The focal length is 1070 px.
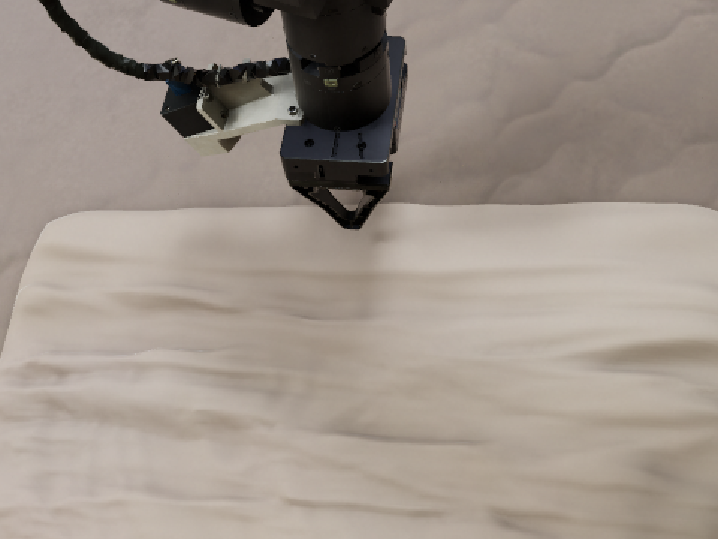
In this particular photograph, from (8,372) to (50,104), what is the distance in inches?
9.21

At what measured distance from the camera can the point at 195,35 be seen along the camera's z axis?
0.856m

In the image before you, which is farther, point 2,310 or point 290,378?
point 2,310

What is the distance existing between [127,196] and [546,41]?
1.080 feet

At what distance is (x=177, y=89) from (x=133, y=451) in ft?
0.783

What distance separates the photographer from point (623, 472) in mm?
625

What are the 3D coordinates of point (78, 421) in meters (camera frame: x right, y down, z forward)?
(-0.190, 0.103, 0.723)

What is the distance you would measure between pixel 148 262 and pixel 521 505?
0.308 metres

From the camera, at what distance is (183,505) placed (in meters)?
0.674

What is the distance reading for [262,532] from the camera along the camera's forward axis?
2.169ft

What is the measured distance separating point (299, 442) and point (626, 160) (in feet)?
0.944

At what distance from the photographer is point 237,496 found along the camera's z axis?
67.8 centimetres

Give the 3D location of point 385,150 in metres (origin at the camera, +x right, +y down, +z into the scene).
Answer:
(0.015, -0.068, 0.619)

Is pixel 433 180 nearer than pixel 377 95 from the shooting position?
No

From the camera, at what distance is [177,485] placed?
0.691 meters

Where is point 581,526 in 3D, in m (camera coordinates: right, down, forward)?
(0.127, 0.147, 0.621)

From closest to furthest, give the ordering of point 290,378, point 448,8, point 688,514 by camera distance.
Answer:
point 688,514
point 290,378
point 448,8

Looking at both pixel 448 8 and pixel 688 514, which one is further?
pixel 448 8

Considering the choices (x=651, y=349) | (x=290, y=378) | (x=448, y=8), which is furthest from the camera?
(x=448, y=8)

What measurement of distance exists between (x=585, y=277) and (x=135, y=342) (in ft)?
1.008

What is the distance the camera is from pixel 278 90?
2.120 feet

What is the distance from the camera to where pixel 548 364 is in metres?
0.662

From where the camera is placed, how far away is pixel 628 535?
2.016ft
